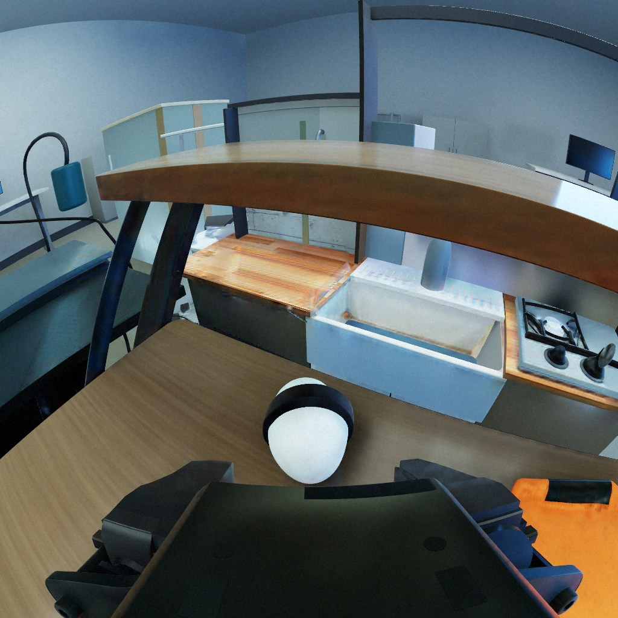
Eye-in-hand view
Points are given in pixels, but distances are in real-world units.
Can you measure the spot at (229, 133) to the spot at (405, 447)?
Answer:
756 millimetres.
From this vantage point, how far off is the white egg at (300, 416)?
Answer:
115 millimetres.
What is the distance between the camera and the spot at (321, 517)?
Answer:
23 millimetres.
